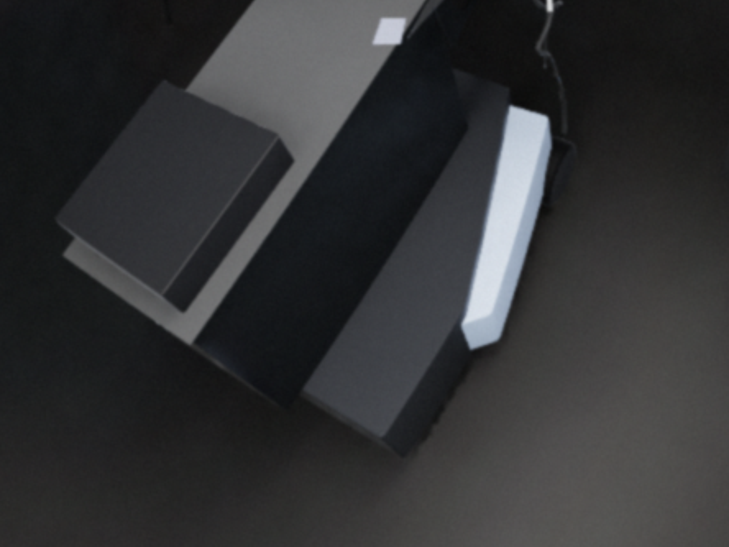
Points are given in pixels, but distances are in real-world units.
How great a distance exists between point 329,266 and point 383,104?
26.5 centimetres

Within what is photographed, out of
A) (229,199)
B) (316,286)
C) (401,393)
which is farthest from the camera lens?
(401,393)

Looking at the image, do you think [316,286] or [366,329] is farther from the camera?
[366,329]

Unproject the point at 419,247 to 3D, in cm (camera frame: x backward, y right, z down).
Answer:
(-144.8, 9.7, -4.6)

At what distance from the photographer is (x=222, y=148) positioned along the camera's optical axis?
1061mm

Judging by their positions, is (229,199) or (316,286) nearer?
(229,199)

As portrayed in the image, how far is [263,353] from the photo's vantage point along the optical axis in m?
1.217

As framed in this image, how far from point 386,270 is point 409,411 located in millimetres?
252

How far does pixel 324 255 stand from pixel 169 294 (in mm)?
299

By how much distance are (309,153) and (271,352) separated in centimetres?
32.1

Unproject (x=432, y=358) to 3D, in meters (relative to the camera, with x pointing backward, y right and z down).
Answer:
(-1.364, 0.115, 0.143)

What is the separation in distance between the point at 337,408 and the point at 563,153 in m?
0.677

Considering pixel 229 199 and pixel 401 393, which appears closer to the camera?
pixel 229 199

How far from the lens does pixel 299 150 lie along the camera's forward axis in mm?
1109

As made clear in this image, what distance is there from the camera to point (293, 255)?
1.157 m

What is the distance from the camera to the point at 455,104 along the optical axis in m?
1.413

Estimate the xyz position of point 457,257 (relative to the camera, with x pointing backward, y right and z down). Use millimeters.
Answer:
(-1423, 162, -27)

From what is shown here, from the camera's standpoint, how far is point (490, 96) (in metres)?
1.531

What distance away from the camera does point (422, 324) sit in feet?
4.564

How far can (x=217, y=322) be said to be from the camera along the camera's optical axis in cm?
106.9

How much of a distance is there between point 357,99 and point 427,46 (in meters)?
0.191

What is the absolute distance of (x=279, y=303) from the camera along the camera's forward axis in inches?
46.76

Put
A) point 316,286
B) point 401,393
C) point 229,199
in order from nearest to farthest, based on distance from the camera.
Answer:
1. point 229,199
2. point 316,286
3. point 401,393
